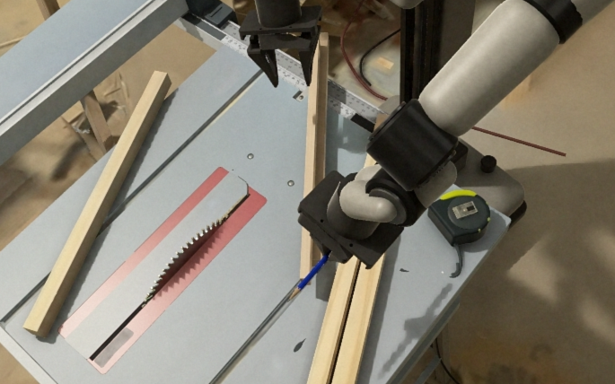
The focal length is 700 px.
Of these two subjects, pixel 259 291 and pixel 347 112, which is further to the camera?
pixel 347 112

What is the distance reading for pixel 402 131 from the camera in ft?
1.93

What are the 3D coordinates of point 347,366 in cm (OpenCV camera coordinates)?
(5.0, 21.9, 88.6)

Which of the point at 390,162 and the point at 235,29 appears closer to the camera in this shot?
the point at 390,162

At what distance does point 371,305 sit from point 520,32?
0.45 m

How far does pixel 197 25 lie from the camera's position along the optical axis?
1241 millimetres

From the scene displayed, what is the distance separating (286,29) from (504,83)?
38.2cm

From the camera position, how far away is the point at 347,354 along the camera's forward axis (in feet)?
2.93

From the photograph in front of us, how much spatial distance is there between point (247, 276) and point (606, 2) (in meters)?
0.59

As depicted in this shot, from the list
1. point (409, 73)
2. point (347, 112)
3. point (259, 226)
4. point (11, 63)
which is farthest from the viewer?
point (409, 73)

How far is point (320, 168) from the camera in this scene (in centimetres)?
103.1

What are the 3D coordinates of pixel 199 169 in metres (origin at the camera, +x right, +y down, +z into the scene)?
(-0.166, -0.035, 1.083)

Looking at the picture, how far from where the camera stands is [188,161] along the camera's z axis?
109.3 cm

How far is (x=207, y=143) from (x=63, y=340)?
1.182 feet

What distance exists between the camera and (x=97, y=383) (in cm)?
93.1

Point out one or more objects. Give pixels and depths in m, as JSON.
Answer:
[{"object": "blade insert", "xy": [170, 236], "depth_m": 1.029}, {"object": "aluminium rip fence", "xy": [136, 27], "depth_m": 1.174}, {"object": "pale wooden strip", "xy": [321, 80], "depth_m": 1.112}]

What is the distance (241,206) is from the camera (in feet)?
3.42

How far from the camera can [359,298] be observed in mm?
929
